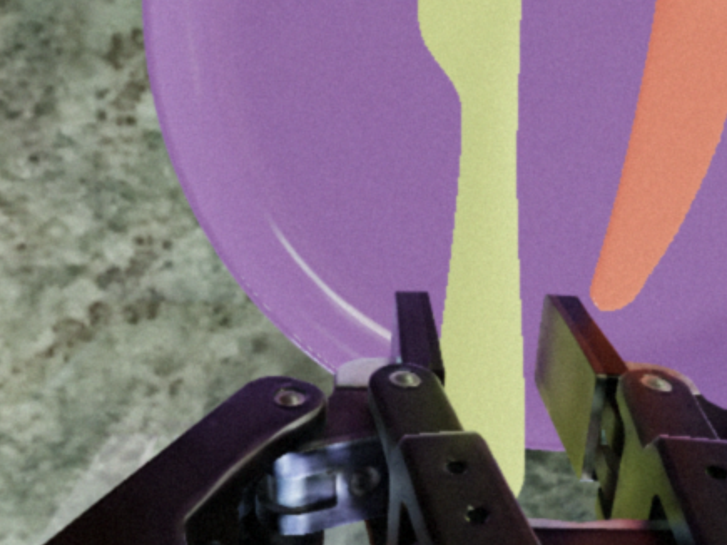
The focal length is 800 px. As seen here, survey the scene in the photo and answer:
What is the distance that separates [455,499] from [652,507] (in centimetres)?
3.1

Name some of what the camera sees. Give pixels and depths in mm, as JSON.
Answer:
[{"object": "yellow-green knife", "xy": [462, 2], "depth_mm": 167}, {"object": "orange utensil", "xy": [647, 188], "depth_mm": 180}]

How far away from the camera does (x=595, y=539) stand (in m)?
0.095

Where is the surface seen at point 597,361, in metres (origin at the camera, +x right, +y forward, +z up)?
(0.041, 0.139, -0.016)

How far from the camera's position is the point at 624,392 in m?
0.125

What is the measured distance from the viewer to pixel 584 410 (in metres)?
0.141

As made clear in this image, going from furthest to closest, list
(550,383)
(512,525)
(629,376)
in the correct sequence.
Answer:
(550,383) → (629,376) → (512,525)

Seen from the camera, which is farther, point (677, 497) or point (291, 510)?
point (291, 510)

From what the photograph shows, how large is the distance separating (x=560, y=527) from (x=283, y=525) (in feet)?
0.143

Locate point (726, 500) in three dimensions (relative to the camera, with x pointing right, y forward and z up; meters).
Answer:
(0.043, 0.093, -0.027)

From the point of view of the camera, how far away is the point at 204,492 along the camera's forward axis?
3.84 inches

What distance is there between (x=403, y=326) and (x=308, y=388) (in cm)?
3.3

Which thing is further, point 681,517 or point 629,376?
point 629,376

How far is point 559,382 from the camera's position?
0.157 m

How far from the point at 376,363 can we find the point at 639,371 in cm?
4.5

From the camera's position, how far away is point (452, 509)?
0.089 meters

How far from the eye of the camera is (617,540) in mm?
95

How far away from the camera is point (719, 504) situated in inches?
3.62
